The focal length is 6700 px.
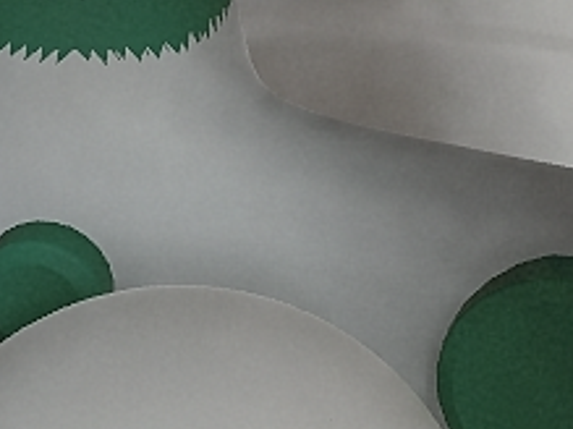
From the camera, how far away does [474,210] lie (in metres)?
0.673

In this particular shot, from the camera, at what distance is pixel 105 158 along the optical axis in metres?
0.678

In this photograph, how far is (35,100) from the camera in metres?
0.677

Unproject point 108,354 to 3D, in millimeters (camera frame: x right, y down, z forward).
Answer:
(-17, 13, 639)

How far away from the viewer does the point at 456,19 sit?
0.757 m

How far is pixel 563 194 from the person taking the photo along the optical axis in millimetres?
674

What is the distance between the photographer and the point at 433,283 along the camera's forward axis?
26.52 inches

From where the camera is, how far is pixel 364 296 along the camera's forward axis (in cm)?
67.6

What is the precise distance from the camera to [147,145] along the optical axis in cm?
67.8

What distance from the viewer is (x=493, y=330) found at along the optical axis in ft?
2.196
